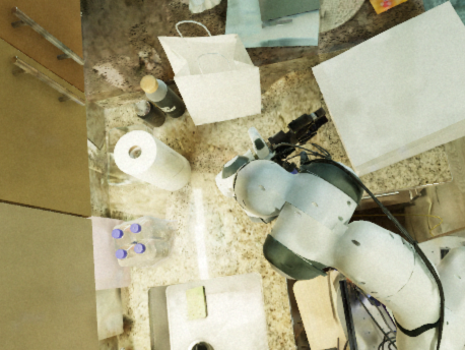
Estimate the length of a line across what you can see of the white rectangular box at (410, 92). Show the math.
Physical span ~ 32.6 cm
Opposite edges: (381, 32), (433, 139)
Apparent span = sqrt((433 - 381)**2 + (139 - 32)**2) = 119 px
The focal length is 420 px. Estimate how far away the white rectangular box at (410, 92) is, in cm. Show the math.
Depth = focal length * physical span / apparent span = 420 * 32.6 / 119 = 115.1 cm
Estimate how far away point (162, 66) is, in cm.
144.7
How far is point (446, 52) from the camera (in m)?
1.105
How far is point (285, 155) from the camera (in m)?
1.147
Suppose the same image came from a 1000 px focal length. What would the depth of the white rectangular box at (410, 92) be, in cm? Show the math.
Depth = focal length * physical span / apparent span = 1000 * 32.6 / 119 = 273.9 cm
